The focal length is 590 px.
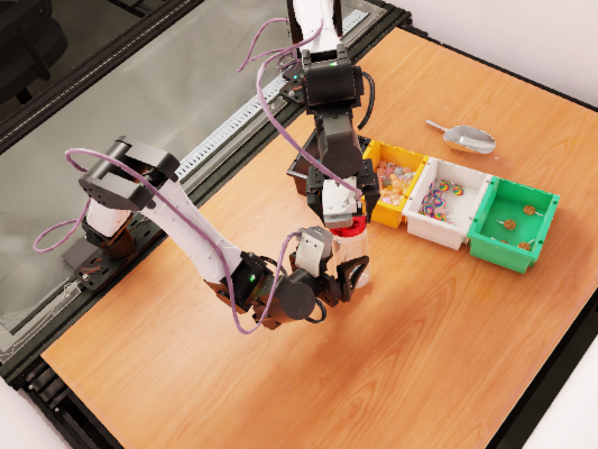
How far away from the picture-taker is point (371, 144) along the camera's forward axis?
1177 millimetres

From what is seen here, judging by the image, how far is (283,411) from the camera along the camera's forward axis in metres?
0.984

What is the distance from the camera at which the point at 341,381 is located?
3.283 ft

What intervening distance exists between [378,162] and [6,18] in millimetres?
1337

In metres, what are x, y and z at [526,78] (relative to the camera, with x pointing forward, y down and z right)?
(1.388, -0.341, 0.530)

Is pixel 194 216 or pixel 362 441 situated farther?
pixel 362 441

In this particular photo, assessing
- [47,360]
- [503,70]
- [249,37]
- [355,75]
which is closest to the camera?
[355,75]

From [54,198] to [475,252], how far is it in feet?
2.965

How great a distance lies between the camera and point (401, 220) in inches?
45.51

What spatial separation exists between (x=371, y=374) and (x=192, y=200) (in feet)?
1.732

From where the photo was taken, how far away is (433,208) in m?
1.164

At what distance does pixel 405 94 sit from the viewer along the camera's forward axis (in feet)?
4.430

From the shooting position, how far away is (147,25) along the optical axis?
1.609m

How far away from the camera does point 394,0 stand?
59.71 inches

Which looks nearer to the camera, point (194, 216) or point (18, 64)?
point (194, 216)

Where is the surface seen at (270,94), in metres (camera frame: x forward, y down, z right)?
(1.405, -0.308, -0.067)

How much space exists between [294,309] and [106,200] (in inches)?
12.26

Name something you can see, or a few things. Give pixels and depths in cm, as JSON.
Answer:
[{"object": "green bin", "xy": [496, 205], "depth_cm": 115.0}, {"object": "white bin", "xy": [467, 210], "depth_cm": 115.2}, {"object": "silver metal scoop", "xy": [468, 135], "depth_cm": 123.9}, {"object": "orange bin", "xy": [373, 149], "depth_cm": 118.1}]
